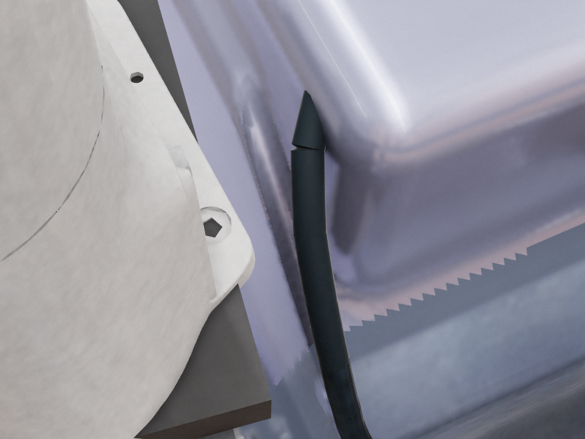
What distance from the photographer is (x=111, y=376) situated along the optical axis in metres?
0.296

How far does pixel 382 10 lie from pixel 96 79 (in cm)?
21.5

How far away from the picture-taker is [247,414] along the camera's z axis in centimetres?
34.3

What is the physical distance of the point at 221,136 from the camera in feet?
1.803

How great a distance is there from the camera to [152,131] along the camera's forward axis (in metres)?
0.290

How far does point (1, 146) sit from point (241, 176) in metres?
0.356

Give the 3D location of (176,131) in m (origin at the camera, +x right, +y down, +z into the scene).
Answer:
(-0.048, -0.036, 0.381)

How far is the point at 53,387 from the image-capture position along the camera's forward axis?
275 millimetres

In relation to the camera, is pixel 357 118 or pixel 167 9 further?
pixel 167 9

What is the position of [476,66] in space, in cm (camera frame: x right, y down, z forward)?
(7.9, -6.6, 39.8)

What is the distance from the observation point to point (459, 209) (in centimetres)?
47.3

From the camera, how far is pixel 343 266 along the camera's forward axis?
50.4cm

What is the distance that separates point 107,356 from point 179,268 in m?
0.037

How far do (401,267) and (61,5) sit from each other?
351mm

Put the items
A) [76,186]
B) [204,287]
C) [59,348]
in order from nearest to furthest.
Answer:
[76,186]
[59,348]
[204,287]

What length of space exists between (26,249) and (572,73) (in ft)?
0.914

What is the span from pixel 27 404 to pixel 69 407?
0.059 feet

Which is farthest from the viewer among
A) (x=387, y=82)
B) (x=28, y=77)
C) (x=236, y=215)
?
(x=387, y=82)

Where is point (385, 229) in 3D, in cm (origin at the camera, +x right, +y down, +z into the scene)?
(4.6, 0.5, 45.6)

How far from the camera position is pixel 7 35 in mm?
165

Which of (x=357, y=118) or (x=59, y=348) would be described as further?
(x=357, y=118)

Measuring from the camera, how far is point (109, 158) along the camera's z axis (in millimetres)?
240
